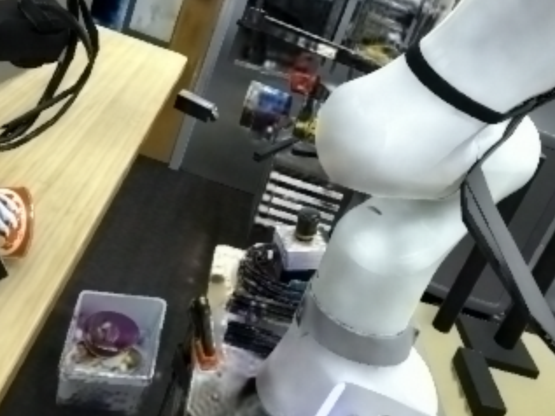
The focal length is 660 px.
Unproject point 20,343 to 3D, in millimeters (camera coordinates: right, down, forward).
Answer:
(-163, 85, 436)

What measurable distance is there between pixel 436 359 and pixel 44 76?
2.247 ft

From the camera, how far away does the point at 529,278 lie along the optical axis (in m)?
0.528

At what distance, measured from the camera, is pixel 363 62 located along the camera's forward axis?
1.212 metres

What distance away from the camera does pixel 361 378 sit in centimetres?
69.2

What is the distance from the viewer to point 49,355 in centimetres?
186.6

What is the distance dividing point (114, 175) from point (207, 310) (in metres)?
0.248

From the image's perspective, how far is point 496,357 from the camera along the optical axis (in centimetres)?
104.1

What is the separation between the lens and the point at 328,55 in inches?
47.97

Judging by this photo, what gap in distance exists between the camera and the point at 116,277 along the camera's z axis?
2.266 meters

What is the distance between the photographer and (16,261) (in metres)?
0.504

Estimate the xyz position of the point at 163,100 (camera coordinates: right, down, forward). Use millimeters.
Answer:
(-154, -148, 899)

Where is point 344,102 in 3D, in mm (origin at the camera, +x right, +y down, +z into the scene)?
(57, -91, 559)

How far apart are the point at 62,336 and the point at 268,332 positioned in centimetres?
124.5

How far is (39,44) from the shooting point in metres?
0.366
